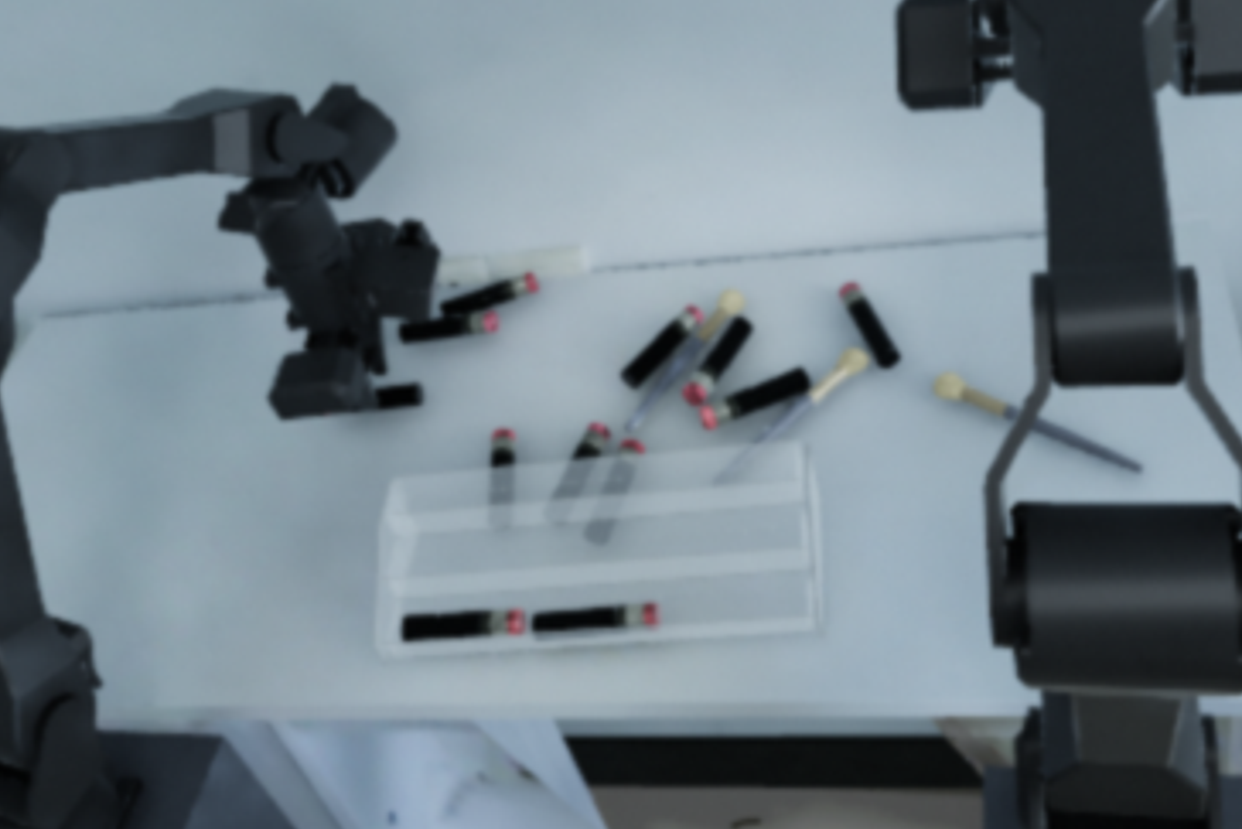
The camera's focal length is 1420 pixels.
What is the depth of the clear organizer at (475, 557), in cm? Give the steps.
True span ≈ 29.5 cm
Opposite edges: (375, 565), (821, 537)
Apparent span = √((821 - 375)² + (565 - 537)²) = 447 px
Depth = focal length × true span / apparent span = 1420 × 29.5 / 447 = 93.7 cm
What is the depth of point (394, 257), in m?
1.030
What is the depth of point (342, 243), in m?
1.010
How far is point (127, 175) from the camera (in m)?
0.838
